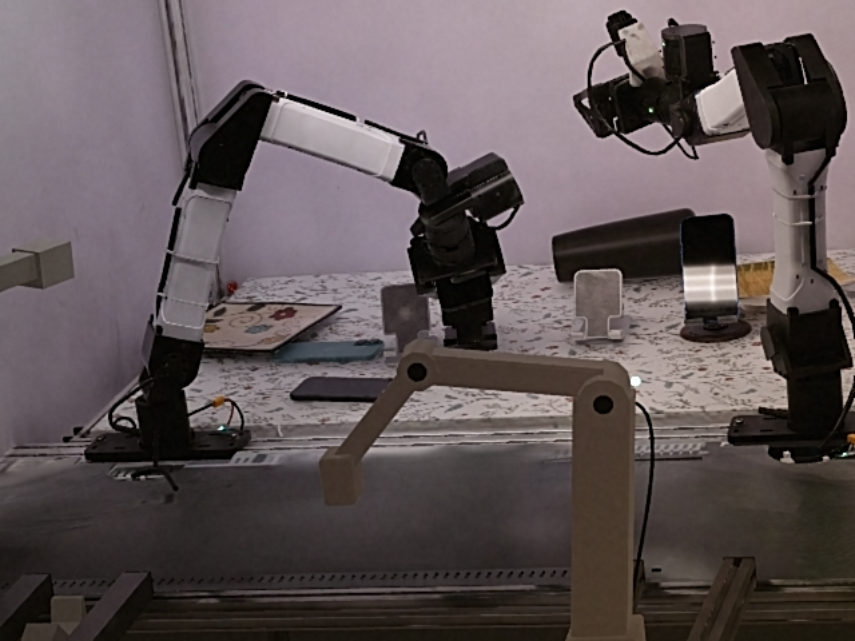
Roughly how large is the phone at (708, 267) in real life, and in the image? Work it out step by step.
Physical size ≈ 14.9 cm
Edge pixels: (706, 215), (712, 322)
Apparent size = sqrt((712 - 706)^2 + (322 - 215)^2) = 107 px
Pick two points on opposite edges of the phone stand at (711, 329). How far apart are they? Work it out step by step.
Physical size ≈ 9.6 cm
Edge pixels: (680, 333), (751, 326)
Apparent size = sqrt((751 - 680)^2 + (333 - 326)^2) = 71 px
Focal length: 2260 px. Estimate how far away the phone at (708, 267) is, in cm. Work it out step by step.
Depth = focal length * physical size / apparent size = 2260 * 14.9 / 107 = 314.7 cm
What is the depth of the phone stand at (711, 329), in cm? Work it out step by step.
Depth = focal length * physical size / apparent size = 2260 * 9.6 / 71 = 305.6 cm
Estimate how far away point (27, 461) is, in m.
2.82
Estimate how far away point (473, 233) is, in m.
2.90
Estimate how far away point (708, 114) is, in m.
2.67
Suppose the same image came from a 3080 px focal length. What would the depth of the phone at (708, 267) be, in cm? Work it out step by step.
Depth = focal length * physical size / apparent size = 3080 * 14.9 / 107 = 428.9 cm
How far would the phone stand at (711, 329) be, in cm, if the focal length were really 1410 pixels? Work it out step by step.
Depth = focal length * physical size / apparent size = 1410 * 9.6 / 71 = 190.6 cm
